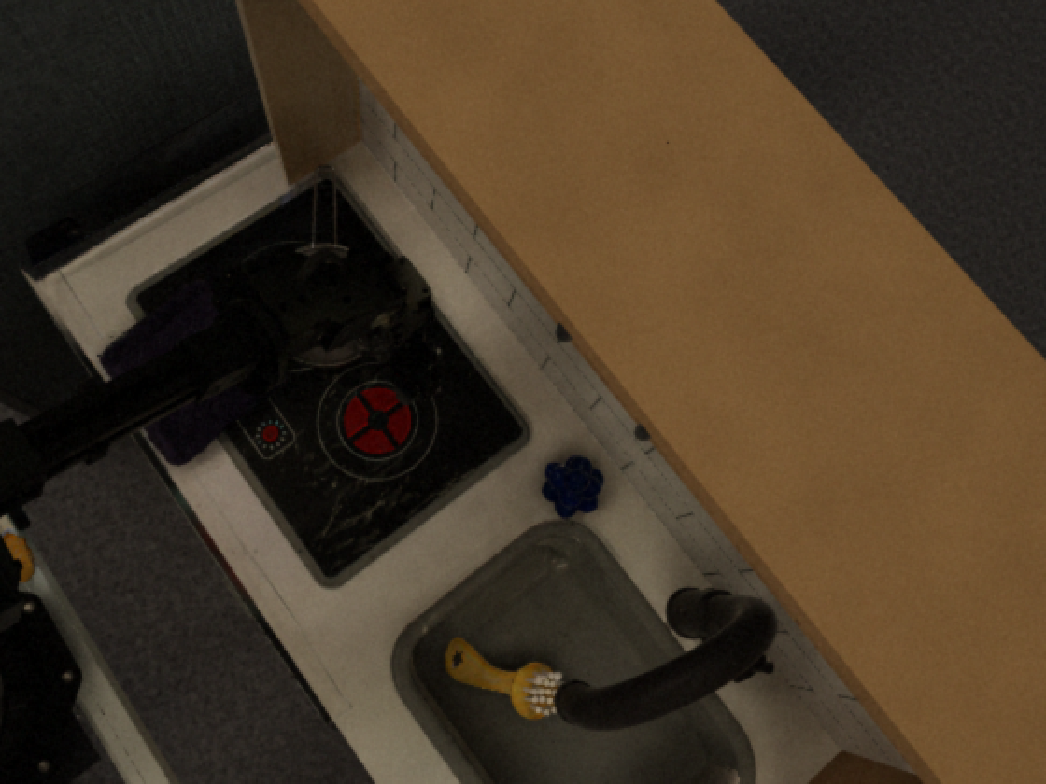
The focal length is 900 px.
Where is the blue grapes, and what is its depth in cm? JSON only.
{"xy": [576, 484], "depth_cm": 65.3}
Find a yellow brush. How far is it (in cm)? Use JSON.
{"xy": [540, 689], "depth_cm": 68.1}
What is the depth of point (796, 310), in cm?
27.6
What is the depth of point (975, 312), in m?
0.280
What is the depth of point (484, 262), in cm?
67.5
